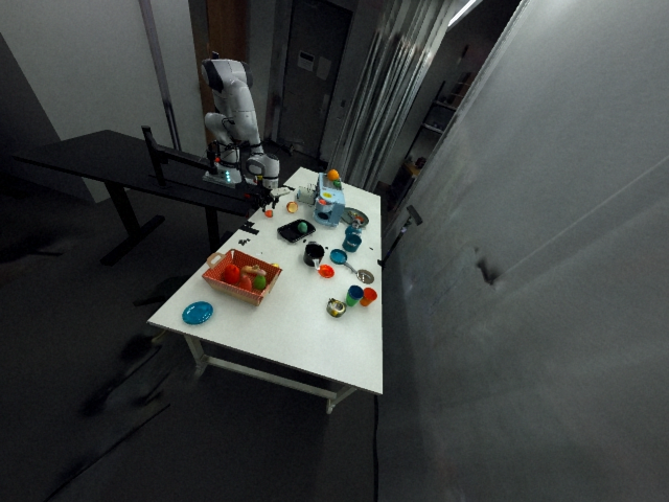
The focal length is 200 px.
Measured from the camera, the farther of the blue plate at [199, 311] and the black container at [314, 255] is the black container.
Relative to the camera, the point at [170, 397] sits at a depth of 113.5 centimeters.
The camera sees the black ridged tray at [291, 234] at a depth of 127.4 centimeters.
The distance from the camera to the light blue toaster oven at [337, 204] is 133.8 centimeters.
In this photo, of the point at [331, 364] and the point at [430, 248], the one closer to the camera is the point at [331, 364].
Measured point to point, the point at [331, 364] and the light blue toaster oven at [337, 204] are 94.1 centimeters apart.
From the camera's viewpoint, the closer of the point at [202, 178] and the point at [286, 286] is the point at [286, 286].
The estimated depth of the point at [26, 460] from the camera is 86.7 centimeters.
